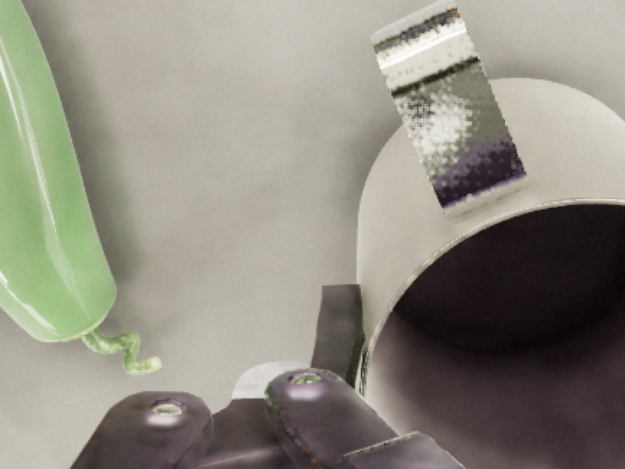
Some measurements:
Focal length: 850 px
estimated depth of the point at 400,208 = 154 mm
the point at 544,19 or the point at 451,137 farther away = the point at 544,19
the small green chilli pepper near 46,231 z distance from camera = 201 mm
